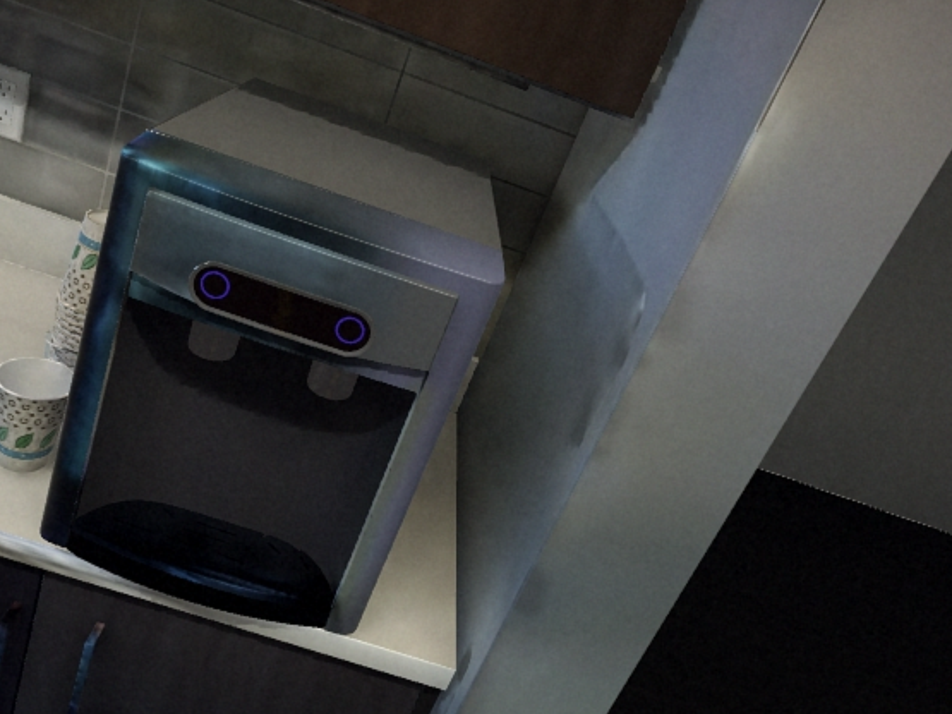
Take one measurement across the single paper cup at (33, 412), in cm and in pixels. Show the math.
Physical size ≈ 13.4 cm
Edges: (33, 357), (33, 471)
Size in the image = 471 − 357 = 114 px
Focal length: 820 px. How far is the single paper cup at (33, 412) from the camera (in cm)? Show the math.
Depth = focal length × physical size ÷ size in the image = 820 × 13.4 ÷ 114 = 96.4 cm
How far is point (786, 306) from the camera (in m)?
0.693
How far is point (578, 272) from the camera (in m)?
1.008
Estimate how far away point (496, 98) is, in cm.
127.5
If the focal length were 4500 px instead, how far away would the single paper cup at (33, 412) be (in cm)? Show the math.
Depth = focal length × physical size ÷ size in the image = 4500 × 13.4 ÷ 114 = 528.9 cm
